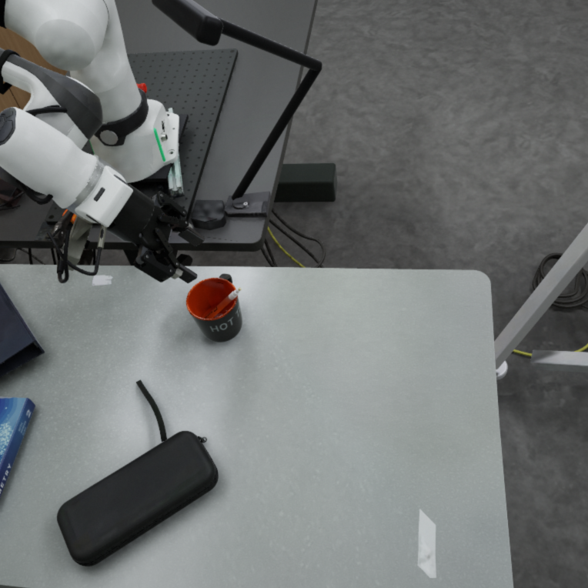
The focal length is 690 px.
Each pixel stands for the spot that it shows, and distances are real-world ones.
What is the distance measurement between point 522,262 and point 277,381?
49.79 inches

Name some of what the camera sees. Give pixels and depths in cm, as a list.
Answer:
- black zippered case (152,494): 99.9 cm

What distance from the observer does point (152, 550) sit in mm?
995

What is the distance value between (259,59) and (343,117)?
1.033m

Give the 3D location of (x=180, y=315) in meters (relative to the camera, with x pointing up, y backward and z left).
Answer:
(-0.040, -1.250, 0.206)

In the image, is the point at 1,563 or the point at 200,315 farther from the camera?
the point at 200,315

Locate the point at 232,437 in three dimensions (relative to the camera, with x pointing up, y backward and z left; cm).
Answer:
(-22.7, -108.8, 9.8)

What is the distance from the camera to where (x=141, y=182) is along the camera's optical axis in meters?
1.438

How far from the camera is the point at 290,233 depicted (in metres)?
2.342

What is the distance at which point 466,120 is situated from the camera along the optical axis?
2573 mm

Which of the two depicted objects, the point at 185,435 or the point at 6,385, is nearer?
the point at 185,435

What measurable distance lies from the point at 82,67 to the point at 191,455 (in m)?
0.660

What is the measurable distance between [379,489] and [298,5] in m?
1.336

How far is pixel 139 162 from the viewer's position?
1.380 metres

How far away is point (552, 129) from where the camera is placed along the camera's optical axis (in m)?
2.482

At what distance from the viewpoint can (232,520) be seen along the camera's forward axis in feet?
3.302

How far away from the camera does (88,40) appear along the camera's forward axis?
1.111 metres

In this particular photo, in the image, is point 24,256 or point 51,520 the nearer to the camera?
point 51,520
